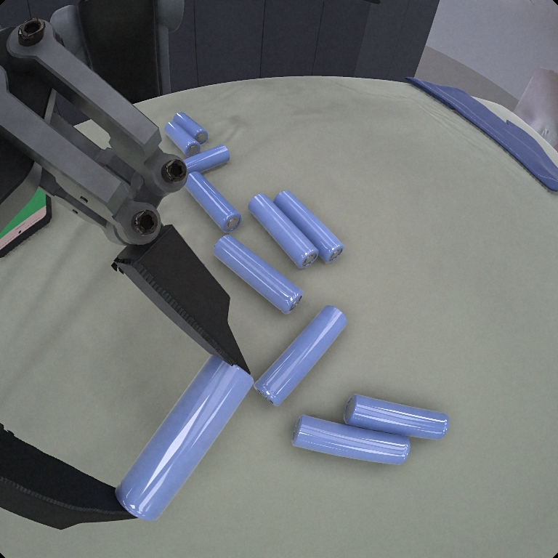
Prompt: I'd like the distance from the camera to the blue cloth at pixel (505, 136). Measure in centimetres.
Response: 44.0

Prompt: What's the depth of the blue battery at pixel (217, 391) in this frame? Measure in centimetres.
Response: 7.7

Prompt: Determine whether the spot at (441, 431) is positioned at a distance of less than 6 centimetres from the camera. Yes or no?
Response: No.

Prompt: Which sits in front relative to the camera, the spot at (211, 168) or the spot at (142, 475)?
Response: spot at (142, 475)

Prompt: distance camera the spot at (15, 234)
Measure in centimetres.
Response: 17.3

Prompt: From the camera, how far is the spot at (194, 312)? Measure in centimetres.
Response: 6.5

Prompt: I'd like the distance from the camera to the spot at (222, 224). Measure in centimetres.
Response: 18.6

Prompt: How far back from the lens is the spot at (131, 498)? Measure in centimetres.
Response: 5.5

